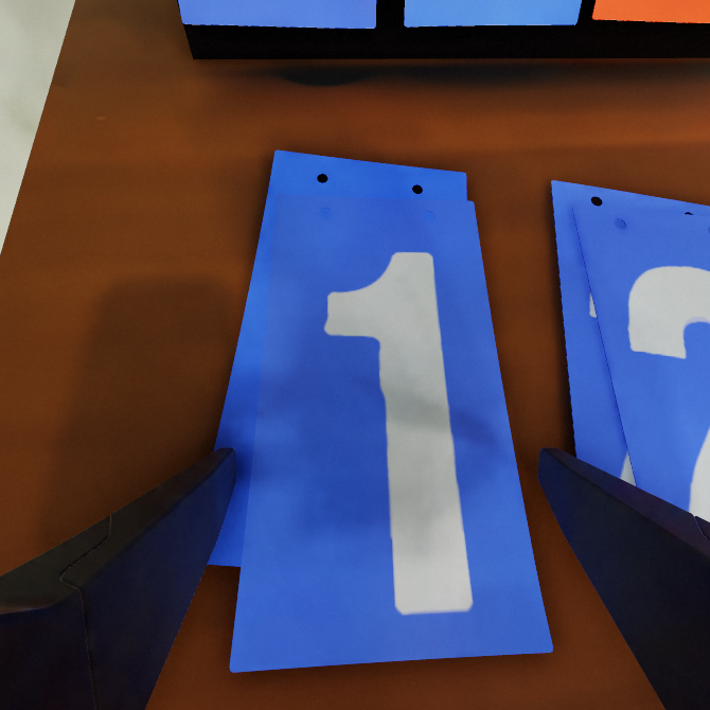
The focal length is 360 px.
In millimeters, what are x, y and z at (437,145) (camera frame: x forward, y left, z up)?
(146, -37, 98)

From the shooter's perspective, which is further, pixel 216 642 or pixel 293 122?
pixel 293 122

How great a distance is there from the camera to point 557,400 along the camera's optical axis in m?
0.129

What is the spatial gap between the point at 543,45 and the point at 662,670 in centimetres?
23.3

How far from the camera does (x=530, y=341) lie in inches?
5.20

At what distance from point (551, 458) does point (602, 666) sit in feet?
0.190

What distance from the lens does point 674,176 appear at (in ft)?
0.499

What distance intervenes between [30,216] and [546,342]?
196 millimetres

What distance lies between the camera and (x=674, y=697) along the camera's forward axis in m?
0.077

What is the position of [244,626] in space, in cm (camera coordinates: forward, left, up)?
(10.6, 2.7, -6.3)

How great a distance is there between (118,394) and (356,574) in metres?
0.088

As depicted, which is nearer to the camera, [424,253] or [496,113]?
[424,253]

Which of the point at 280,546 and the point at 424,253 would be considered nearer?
the point at 280,546

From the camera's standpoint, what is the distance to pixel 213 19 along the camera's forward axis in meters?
0.120

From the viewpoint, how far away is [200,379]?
0.398ft

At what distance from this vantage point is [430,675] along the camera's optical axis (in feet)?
0.371

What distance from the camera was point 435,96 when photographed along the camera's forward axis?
0.152 m
